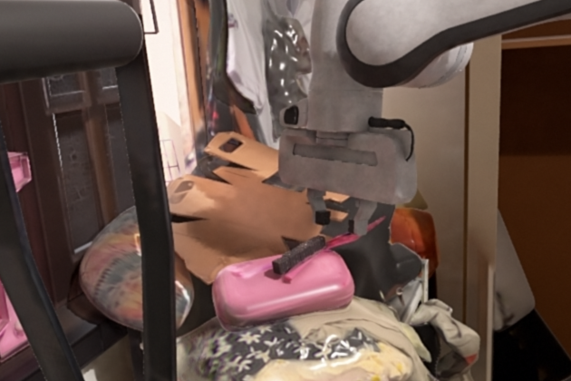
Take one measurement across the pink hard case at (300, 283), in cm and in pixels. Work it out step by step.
Actual size ≈ 15.7 cm
Opposite edges: (214, 302), (349, 273)
Size in pixels = √((349 − 214)² + (302 − 273)²) = 138 px
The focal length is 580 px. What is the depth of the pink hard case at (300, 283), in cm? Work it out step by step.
Depth = focal length × actual size / size in pixels = 580 × 15.7 / 138 = 66.0 cm
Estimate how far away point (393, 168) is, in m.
0.614
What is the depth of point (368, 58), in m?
0.533
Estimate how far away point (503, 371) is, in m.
1.729
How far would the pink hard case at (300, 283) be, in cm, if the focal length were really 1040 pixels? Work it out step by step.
Depth = focal length × actual size / size in pixels = 1040 × 15.7 / 138 = 118.3 cm
